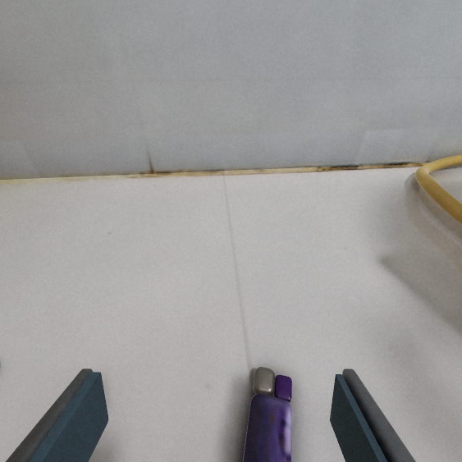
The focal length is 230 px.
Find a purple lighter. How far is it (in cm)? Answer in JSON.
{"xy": [263, 428], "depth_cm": 12.1}
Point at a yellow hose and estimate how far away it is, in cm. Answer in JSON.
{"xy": [449, 203], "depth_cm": 25.9}
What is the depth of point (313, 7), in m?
0.251
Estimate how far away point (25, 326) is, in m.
0.175
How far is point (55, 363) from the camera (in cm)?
15.5
